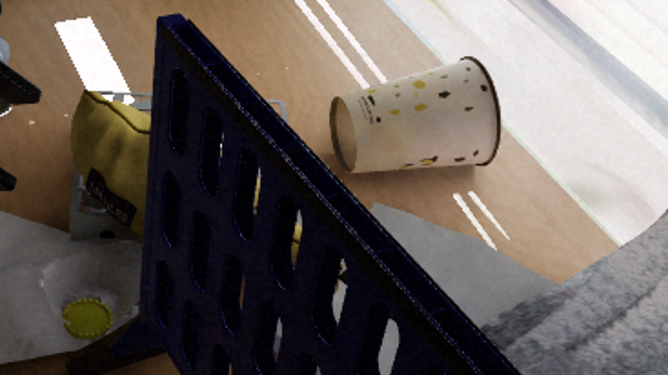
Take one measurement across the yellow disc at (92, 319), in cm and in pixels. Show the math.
Actual size ≈ 3.0 cm
Edge pixels: (65, 319), (112, 319)
Size in the image = 112 - 65 = 47 px
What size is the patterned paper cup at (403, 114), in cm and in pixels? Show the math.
Actual size ≈ 12.9 cm
Edge pixels: (329, 119), (500, 109)
Size in the image = sqrt((500 - 329)^2 + (119 - 109)^2) = 171 px
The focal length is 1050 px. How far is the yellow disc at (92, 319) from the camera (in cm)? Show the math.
Depth = focal length * actual size / size in the image = 1050 * 3.0 / 47 = 67.0 cm
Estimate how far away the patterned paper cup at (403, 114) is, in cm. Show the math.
Depth = focal length * actual size / size in the image = 1050 * 12.9 / 171 = 79.2 cm
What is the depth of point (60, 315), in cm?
66.8
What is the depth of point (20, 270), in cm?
67.7
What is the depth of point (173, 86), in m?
0.526
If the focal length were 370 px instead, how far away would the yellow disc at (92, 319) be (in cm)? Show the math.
Depth = focal length * actual size / size in the image = 370 * 3.0 / 47 = 23.6 cm
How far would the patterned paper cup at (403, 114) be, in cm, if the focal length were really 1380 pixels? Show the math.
Depth = focal length * actual size / size in the image = 1380 * 12.9 / 171 = 104.1 cm
